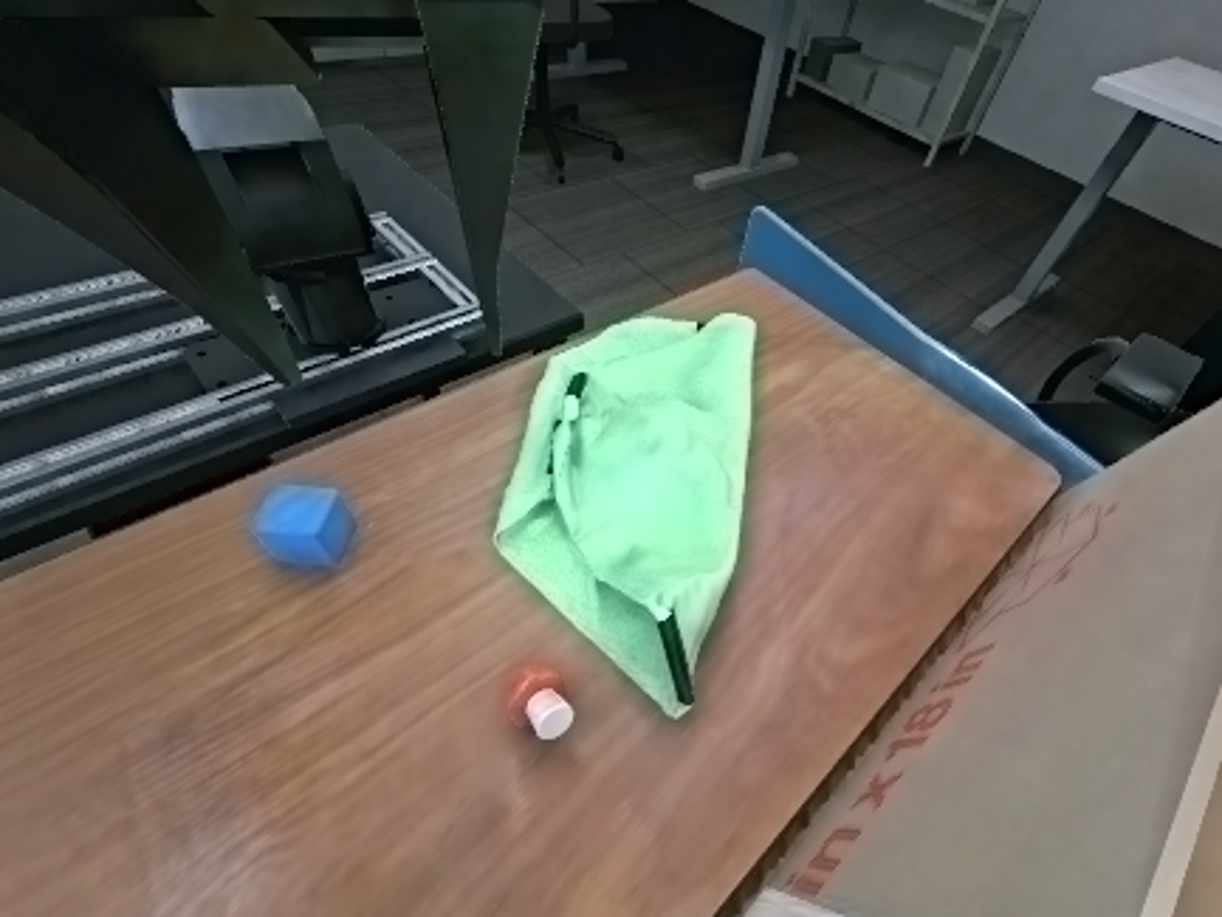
(1) Please work out how wide the green cloth is. (Unit: cm) Return JSON.
Solution: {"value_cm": 14.0}
(2) The green cloth — depth (cm)? Return JSON.
Solution: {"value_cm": 31.5}
(3) Work out how far the blue block at pixel 317,517 is from the green cloth at pixel 670,506. (Unit: cm) Return JSON.
Solution: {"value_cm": 17.8}
